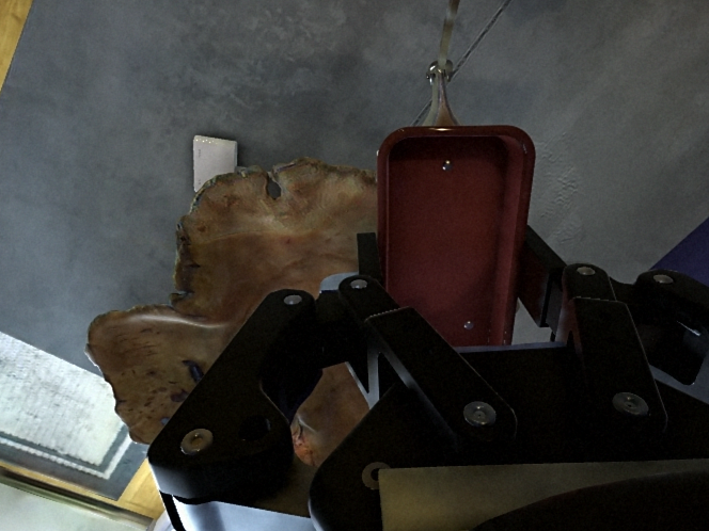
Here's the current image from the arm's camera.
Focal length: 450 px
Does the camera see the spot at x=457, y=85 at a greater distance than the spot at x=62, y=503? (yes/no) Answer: No
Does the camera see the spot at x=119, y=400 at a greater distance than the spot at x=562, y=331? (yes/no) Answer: Yes
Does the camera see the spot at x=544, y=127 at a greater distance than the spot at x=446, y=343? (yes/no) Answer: Yes
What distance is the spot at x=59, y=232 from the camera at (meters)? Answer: 0.330
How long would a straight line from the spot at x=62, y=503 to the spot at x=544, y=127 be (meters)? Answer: 1.913
